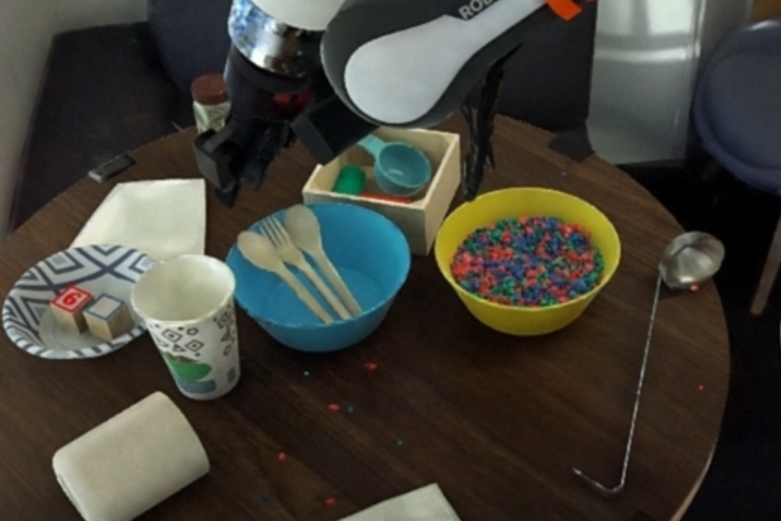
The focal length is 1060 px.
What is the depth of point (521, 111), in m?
2.34
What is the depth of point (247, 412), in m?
0.97
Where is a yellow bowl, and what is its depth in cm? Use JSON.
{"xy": [466, 219], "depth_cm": 105.6}
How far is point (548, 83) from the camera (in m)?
2.29
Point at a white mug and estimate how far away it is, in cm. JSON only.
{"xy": [144, 473], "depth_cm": 84.8}
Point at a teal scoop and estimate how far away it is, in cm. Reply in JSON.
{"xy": [395, 173], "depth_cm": 117.2}
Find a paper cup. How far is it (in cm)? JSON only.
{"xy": [197, 365], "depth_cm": 93.6}
